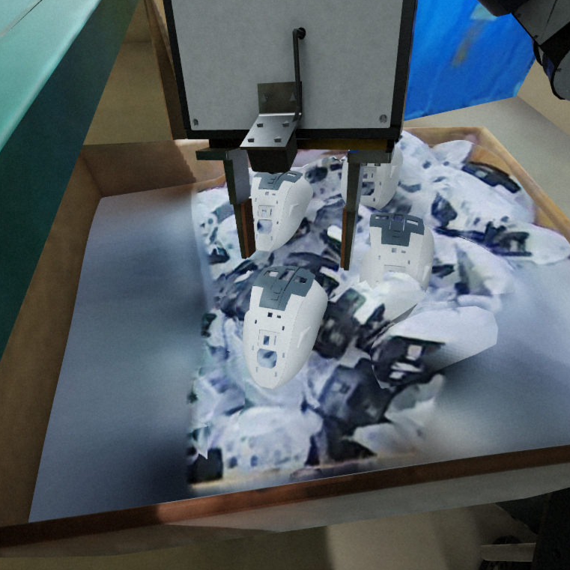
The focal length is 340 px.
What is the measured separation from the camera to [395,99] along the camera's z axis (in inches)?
7.28

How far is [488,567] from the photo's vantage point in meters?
0.626

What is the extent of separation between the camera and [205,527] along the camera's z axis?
0.252 meters

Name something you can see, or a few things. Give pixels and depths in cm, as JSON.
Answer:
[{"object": "white mouse shell", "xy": [302, 327], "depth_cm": 28.2}]

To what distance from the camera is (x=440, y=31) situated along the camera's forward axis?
0.722 meters

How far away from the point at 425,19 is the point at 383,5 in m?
0.712

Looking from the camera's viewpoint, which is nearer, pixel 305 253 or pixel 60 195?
pixel 60 195

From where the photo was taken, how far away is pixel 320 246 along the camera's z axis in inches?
15.17

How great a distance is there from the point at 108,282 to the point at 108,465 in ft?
0.644

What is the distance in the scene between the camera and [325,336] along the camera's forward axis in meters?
0.310

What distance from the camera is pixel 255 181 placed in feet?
1.239

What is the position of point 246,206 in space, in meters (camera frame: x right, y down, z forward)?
(-0.030, -0.061, 0.265)

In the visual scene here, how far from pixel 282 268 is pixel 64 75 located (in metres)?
0.219

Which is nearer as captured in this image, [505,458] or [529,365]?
[505,458]

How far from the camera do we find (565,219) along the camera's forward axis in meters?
0.355

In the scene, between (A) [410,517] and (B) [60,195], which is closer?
(B) [60,195]

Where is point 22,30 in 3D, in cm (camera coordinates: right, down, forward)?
(-20.2, -19.6, 26.1)

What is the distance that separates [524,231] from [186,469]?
0.374 metres
